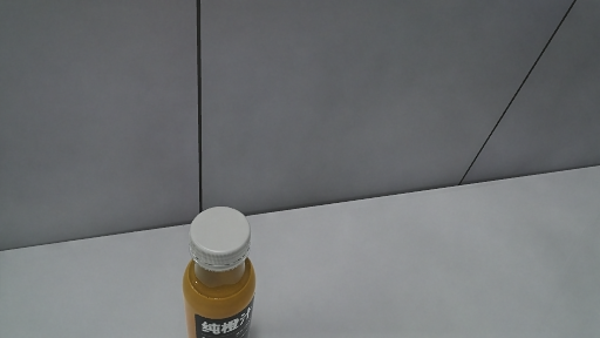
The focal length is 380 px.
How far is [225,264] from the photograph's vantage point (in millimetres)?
233

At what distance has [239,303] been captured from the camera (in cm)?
26.3

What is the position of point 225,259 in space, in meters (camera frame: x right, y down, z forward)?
(-0.045, 0.055, 0.230)

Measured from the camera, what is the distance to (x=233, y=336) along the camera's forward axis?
29.1 centimetres

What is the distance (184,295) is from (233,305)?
3.6 centimetres

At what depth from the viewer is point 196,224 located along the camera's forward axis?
0.778ft

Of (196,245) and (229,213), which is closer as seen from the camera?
(196,245)

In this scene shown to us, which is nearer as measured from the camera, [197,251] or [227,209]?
[197,251]

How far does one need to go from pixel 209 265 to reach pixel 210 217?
0.030m

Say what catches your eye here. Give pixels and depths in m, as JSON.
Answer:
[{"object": "orange juice bottle", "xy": [208, 295], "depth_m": 0.254}]

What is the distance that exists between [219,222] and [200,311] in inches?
2.67

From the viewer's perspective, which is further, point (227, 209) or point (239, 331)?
point (239, 331)

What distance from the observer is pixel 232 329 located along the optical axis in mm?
281

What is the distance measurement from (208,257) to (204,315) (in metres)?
0.059

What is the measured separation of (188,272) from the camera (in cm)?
26.5

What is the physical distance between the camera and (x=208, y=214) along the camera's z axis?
244 mm

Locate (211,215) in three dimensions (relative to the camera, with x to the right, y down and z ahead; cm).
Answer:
(-5.7, 3.0, 24.4)

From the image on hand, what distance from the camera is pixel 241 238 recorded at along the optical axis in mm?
234
